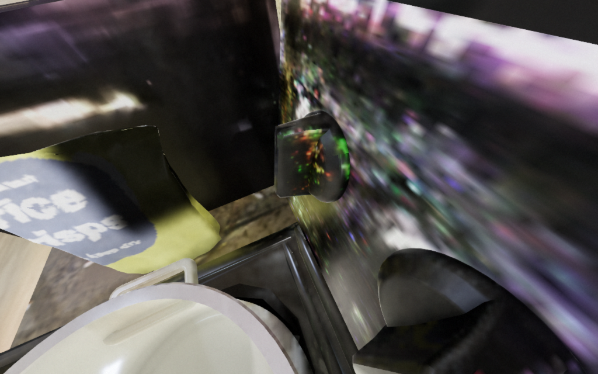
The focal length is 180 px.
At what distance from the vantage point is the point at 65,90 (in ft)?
0.610

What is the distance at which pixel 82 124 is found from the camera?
0.211m

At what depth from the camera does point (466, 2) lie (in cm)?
3.2

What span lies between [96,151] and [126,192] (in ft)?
0.167

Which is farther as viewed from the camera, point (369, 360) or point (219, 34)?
point (219, 34)

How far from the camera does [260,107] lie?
0.923ft

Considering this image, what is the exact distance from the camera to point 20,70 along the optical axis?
0.166 metres

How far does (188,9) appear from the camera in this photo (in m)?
0.180

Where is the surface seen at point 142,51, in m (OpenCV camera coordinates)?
(-0.163, -0.141, 0.188)

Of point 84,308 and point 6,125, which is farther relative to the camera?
point 84,308

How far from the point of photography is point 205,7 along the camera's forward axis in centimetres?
18.4

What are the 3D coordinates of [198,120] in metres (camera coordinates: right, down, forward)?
(-0.143, -0.095, 0.258)

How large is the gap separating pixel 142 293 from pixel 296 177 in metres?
0.151

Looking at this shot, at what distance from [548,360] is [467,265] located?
1.6cm

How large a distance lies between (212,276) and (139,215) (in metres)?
0.129

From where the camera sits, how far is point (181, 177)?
315 millimetres
